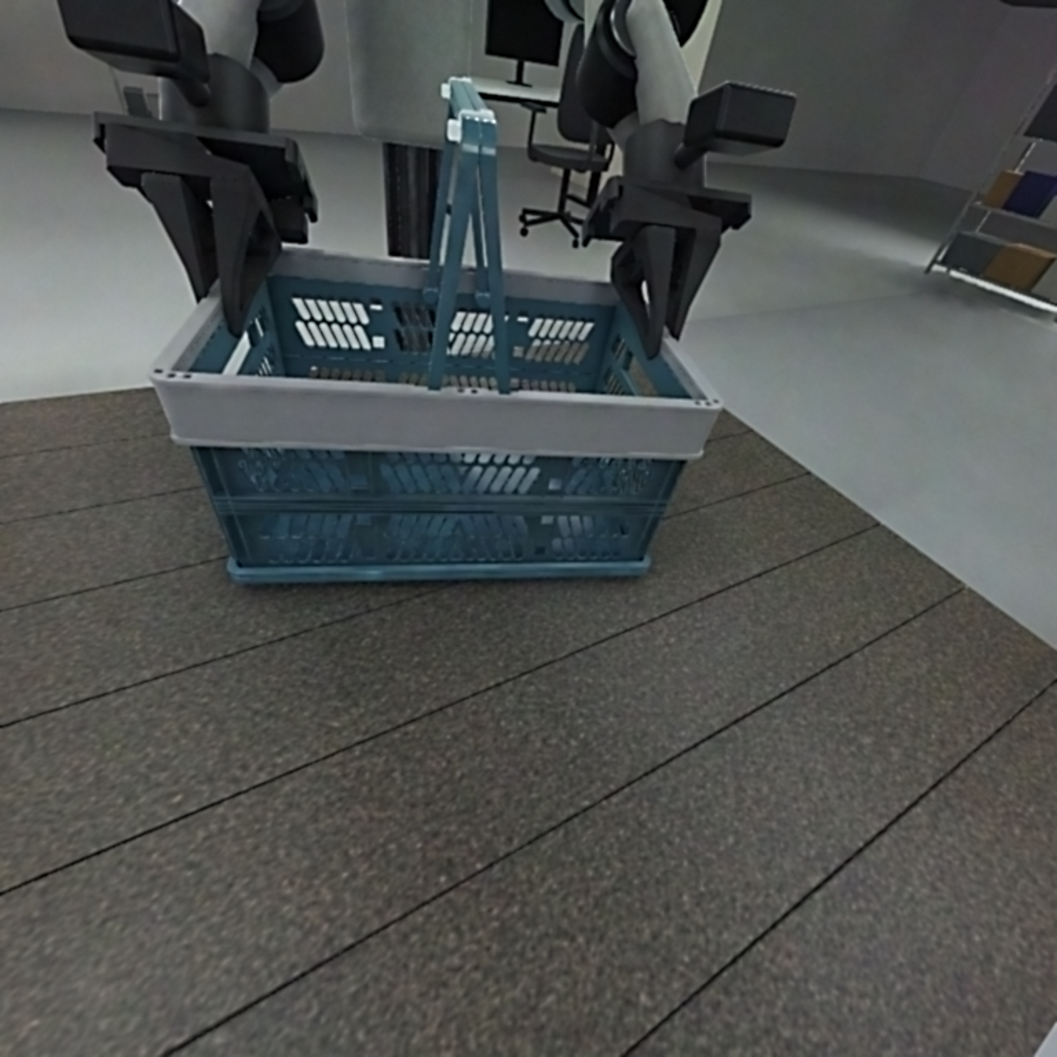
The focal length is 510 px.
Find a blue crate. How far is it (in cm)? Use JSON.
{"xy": [512, 497], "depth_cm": 32.3}
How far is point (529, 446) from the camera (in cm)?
29.1
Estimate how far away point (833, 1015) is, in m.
0.225
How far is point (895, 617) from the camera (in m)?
0.408
